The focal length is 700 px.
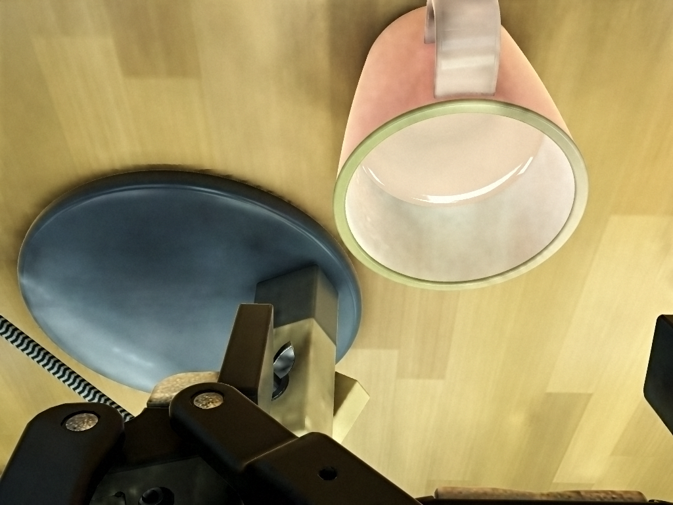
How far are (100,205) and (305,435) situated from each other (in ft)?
0.636

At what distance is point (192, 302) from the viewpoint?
301mm

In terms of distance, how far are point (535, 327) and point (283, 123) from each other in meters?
0.158

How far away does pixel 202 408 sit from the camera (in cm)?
10.8

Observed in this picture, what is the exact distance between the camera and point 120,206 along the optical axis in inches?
10.44

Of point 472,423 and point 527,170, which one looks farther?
point 472,423

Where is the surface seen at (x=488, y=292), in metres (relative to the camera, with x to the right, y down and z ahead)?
(0.067, 0.017, 0.308)

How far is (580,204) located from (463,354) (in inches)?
6.77

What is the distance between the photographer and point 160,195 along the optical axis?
26.1 centimetres

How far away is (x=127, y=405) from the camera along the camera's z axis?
1.259 feet

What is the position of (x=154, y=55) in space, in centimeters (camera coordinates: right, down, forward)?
(-6.0, -6.4, 22.9)

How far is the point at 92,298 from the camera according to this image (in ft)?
0.992

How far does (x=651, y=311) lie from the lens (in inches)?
12.38

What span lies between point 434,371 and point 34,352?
0.610 feet

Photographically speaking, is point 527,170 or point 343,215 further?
point 527,170

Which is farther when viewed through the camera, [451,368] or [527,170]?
[451,368]

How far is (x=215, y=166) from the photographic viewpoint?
0.262 metres
